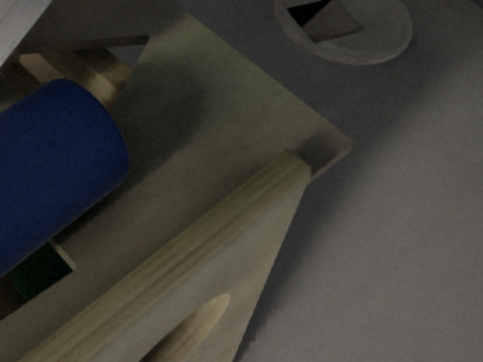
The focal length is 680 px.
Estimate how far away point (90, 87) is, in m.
0.203
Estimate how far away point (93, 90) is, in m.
0.203
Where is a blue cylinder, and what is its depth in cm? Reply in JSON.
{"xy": [65, 136], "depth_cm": 13.9}
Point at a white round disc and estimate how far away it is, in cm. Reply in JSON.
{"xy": [335, 8], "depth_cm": 41.7}
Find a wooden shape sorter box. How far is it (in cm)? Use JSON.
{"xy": [212, 274], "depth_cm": 15.0}
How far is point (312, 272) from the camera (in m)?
0.300
